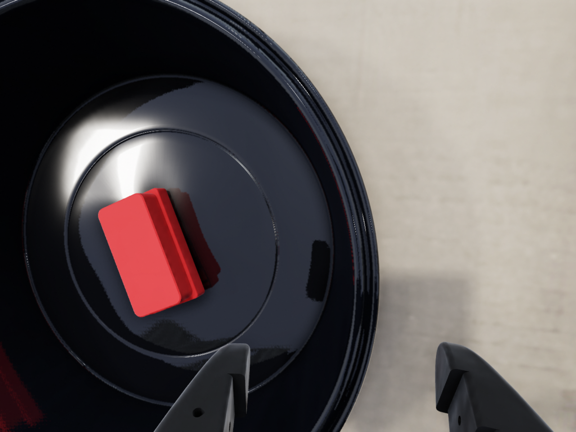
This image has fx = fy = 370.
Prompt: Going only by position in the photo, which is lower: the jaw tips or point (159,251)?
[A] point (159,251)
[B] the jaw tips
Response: B

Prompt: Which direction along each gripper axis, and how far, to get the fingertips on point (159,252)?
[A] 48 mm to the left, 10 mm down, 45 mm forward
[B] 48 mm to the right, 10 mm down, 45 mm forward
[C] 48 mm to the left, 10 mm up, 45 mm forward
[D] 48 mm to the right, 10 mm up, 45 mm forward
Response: A

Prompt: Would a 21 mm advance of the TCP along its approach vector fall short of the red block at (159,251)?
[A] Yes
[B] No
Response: A

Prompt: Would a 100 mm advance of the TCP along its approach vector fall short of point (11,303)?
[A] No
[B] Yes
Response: A

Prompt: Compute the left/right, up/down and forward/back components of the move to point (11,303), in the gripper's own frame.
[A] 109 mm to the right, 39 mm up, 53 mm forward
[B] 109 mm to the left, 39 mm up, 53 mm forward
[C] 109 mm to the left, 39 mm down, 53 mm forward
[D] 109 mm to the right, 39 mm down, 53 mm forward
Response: C

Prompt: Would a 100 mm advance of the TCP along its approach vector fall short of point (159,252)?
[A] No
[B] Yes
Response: A

